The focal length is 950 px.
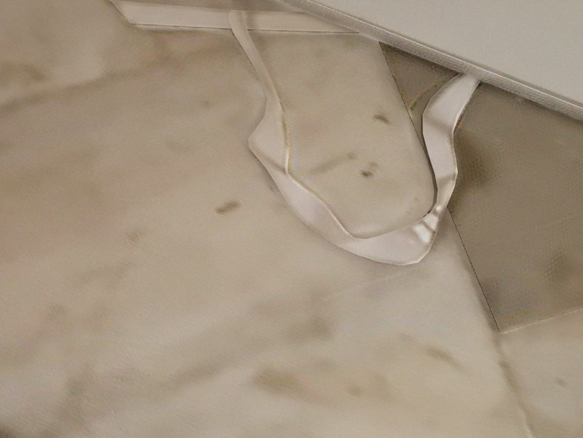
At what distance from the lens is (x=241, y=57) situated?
2.347ft

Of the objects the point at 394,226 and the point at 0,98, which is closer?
the point at 394,226

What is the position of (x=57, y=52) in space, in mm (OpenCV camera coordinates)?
(-178, -127, 728)

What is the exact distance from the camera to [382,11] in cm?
70.5

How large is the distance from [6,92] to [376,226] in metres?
0.297

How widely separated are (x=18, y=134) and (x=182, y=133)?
12.1 cm

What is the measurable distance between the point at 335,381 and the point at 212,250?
124mm

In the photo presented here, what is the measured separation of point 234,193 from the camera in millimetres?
666

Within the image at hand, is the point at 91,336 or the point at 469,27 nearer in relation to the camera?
the point at 91,336

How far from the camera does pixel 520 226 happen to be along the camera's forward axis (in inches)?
25.17

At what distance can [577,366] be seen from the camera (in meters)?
0.599

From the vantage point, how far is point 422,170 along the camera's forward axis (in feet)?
2.181

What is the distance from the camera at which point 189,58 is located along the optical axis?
0.718 m

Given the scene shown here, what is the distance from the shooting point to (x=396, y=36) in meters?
0.697

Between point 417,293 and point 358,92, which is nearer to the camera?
point 417,293

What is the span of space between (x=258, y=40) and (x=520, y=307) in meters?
0.278

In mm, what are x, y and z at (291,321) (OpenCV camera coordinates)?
(0, 67, 623)
